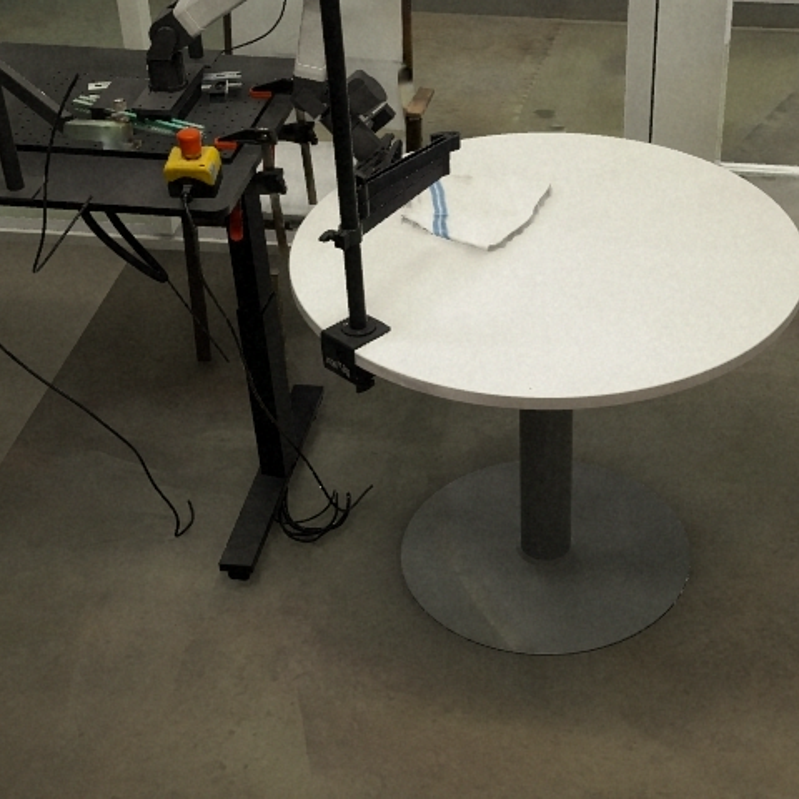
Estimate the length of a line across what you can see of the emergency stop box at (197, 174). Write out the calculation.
Real span ≈ 10.1 cm
Endpoints: (163, 174), (223, 174)
Span in pixels = 223 − 163 = 60 px
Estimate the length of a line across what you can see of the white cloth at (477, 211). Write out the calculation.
Real span ≈ 23.3 cm
Endpoints: (402, 209), (532, 213)
Span in pixels = √((532 − 402)² + (213 − 209)²) = 130 px
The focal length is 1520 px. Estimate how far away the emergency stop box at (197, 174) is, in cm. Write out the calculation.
Distance from the camera = focal length × real span ÷ span in pixels = 1520 × 10.1 ÷ 60 = 255.9 cm
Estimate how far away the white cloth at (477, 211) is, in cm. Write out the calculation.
Distance from the camera = focal length × real span ÷ span in pixels = 1520 × 23.3 ÷ 130 = 272.4 cm
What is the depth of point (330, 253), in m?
2.620
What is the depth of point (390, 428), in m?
3.386
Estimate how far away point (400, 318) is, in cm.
245.7
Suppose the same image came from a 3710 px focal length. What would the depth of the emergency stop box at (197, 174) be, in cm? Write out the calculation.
Distance from the camera = focal length × real span ÷ span in pixels = 3710 × 10.1 ÷ 60 = 624.5 cm
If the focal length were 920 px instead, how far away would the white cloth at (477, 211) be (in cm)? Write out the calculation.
Distance from the camera = focal length × real span ÷ span in pixels = 920 × 23.3 ÷ 130 = 164.9 cm
